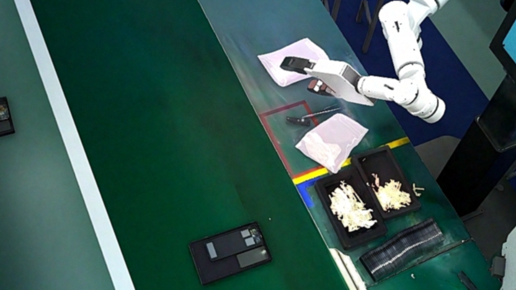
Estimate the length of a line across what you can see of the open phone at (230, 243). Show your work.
True span ≈ 14.9 cm
Edges: (206, 252), (260, 234)
Span in the image = √((260 − 206)² + (252 − 234)²) = 57 px
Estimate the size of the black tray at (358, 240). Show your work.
True span ≈ 21.8 cm
Edges: (334, 173), (367, 242)
Span in the image = √((367 − 334)² + (242 − 173)²) = 76 px
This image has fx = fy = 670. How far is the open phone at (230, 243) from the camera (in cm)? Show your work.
Depth = focal length × true span ÷ span in the image = 670 × 14.9 ÷ 57 = 175.1 cm
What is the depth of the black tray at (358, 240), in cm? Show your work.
Depth = focal length × true span ÷ span in the image = 670 × 21.8 ÷ 76 = 192.2 cm
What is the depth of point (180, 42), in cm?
212.8
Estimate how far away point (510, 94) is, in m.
1.906
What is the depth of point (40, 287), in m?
1.643
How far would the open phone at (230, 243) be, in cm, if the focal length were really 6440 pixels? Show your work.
Depth = focal length × true span ÷ span in the image = 6440 × 14.9 ÷ 57 = 1683.4 cm
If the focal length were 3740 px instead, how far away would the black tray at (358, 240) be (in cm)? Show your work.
Depth = focal length × true span ÷ span in the image = 3740 × 21.8 ÷ 76 = 1072.8 cm
